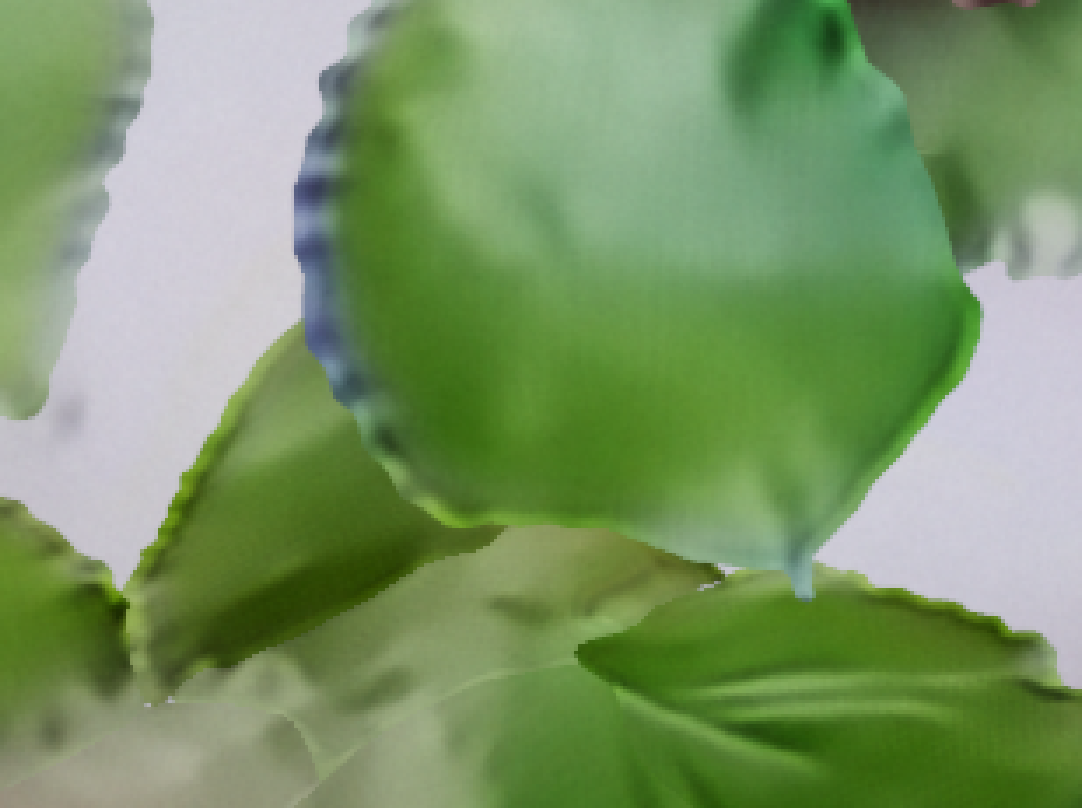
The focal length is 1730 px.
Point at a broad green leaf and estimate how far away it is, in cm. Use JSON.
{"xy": [747, 211], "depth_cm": 15.5}
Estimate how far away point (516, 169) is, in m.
0.146
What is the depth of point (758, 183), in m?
0.154
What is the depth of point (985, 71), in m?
0.171
